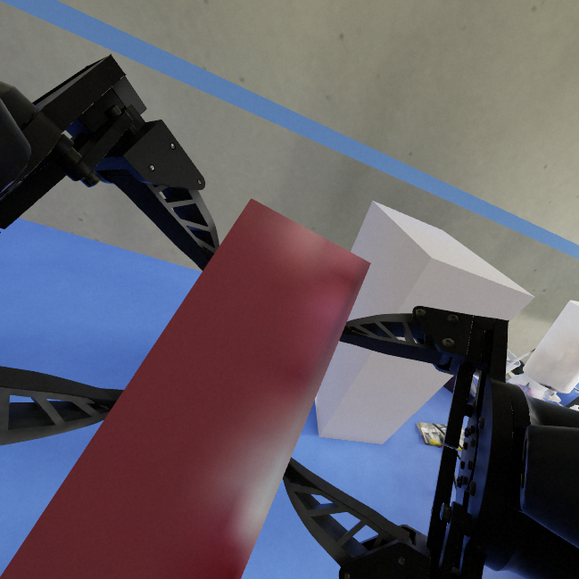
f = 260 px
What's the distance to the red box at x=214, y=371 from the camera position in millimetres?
133 mm
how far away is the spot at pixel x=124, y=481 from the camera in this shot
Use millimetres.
115 mm
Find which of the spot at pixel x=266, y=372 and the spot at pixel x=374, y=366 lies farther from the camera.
the spot at pixel x=374, y=366
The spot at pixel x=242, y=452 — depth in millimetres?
125 mm
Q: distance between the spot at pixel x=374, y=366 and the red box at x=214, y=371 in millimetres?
200 mm
